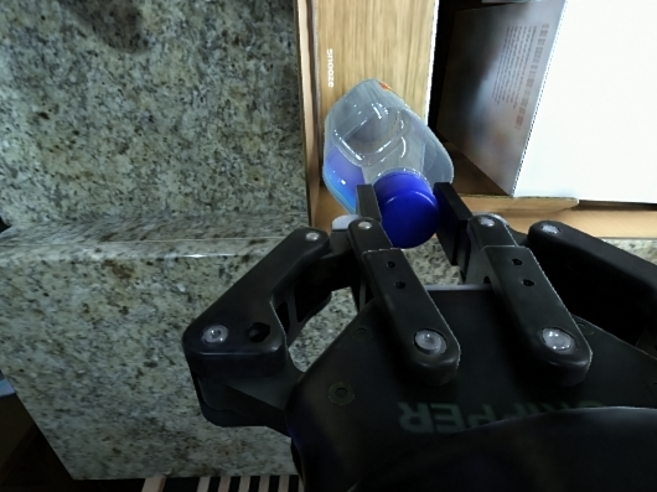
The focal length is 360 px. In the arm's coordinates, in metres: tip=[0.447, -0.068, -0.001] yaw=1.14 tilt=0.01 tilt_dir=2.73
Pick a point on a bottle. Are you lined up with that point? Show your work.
Bottle: at (365, 136)
Spot straight below the gripper: (380, 152)
Gap right in the image ~ -0.014 m
Gap up in the image ~ 0.024 m
Image right, in the arm's axes = (cos(yaw), sin(yaw)) = (cos(1.14), sin(1.14)) = (0.418, 0.909)
Image up, in the arm's axes = (-sin(yaw), cos(yaw)) = (-0.909, 0.418)
Move = gap right * image right + gap up * image up = -0.014 * (0.418, 0.909) + 0.024 * (-0.909, 0.418) = (-0.028, -0.003) m
New position = tip + move = (0.447, -0.068) + (-0.028, -0.003) = (0.419, -0.071) m
Distance to move = sqrt((-0.028)**2 + (-0.003)**2) = 0.028 m
Lined up (within 0.02 m)? 0.028 >= 0.02, so no
